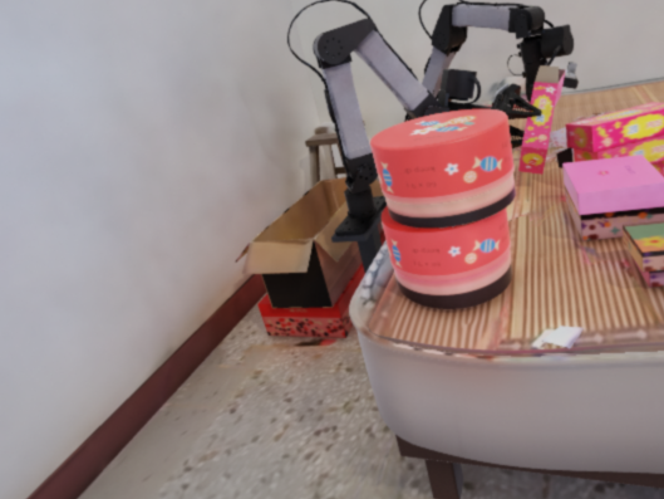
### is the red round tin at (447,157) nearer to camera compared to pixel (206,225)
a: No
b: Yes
b

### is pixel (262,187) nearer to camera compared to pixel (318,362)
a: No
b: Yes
a

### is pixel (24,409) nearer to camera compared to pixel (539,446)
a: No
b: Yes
a

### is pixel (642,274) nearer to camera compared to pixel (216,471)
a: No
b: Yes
b

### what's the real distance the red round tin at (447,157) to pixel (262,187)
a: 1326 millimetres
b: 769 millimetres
a

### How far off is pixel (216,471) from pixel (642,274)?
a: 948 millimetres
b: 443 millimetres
a

